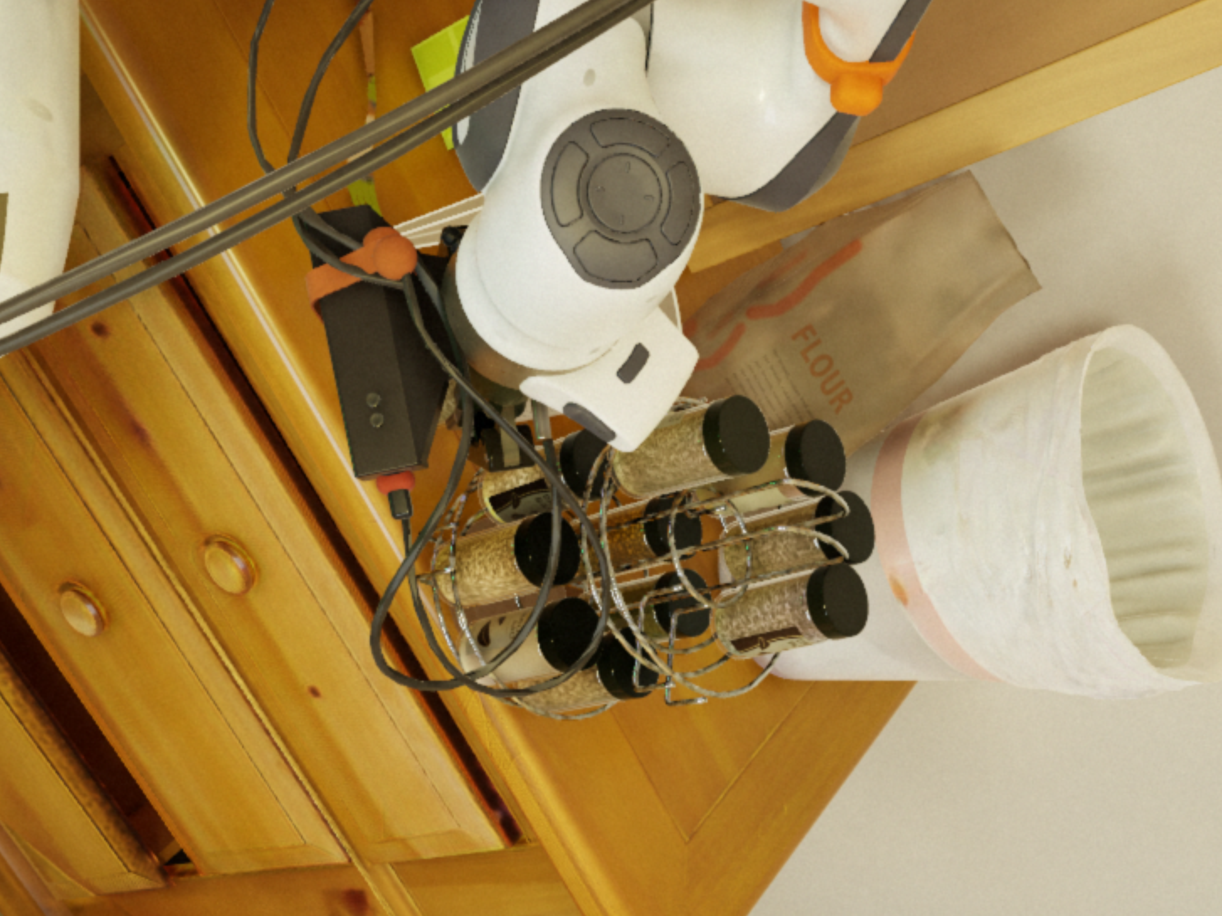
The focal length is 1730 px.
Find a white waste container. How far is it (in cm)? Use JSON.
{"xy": [1085, 641], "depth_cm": 108.7}
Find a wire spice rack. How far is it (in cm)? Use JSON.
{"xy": [641, 634], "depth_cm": 95.3}
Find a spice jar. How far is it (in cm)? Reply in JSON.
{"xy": [483, 584], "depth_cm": 102.9}
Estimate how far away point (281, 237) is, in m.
1.031
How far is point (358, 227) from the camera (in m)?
0.845
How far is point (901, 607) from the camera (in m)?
1.171
